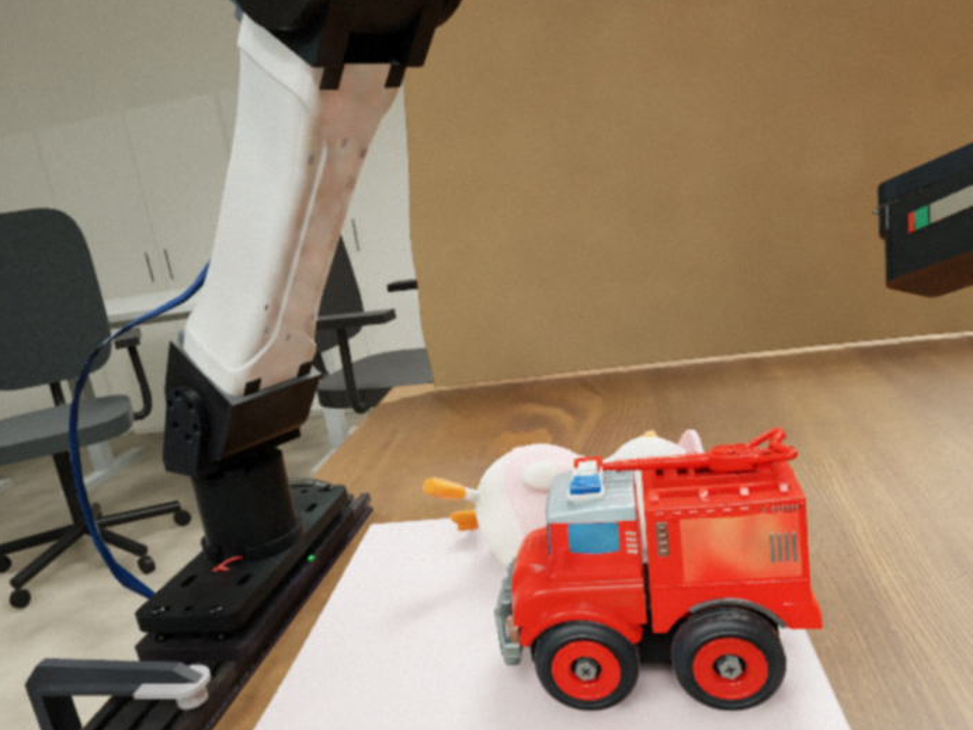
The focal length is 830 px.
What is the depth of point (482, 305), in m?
1.02
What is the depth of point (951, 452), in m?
0.63
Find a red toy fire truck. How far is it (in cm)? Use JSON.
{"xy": [722, 590], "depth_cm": 24.6}
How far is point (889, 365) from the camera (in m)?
0.86
